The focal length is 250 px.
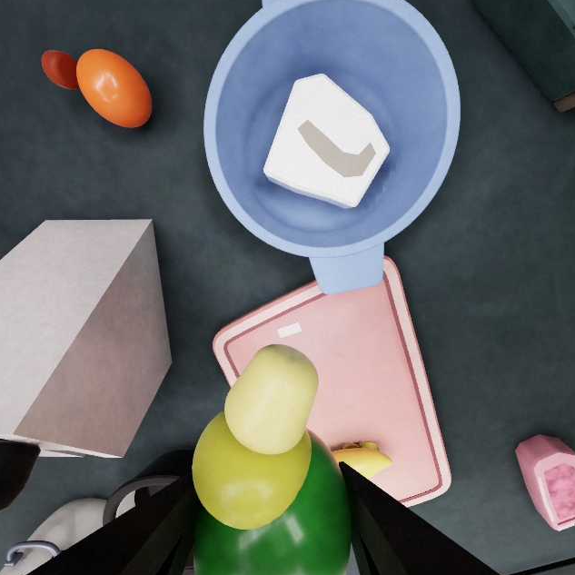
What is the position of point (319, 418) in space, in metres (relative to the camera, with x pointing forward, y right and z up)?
(0.204, 0.026, -0.106)

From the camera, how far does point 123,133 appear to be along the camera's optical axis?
0.534 ft

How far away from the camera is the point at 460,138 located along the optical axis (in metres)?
0.159

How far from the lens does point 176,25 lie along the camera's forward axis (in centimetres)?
14.8

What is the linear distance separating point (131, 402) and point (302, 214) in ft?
0.523

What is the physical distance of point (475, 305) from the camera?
0.614 feet

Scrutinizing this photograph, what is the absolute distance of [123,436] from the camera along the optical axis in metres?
0.145

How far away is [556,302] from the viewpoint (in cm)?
18.5

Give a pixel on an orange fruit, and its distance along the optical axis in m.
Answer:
[111, 84], 0.127 m

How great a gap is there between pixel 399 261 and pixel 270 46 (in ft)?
0.468

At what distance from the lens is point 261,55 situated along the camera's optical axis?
0.120m

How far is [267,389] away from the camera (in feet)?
0.179

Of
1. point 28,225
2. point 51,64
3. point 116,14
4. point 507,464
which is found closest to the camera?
point 51,64

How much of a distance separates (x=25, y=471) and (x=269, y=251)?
155 mm

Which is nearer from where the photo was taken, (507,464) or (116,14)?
(116,14)

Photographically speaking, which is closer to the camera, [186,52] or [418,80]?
[418,80]

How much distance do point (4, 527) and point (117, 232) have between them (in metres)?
0.345

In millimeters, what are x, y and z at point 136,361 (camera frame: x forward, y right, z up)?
(158, -94, -46)
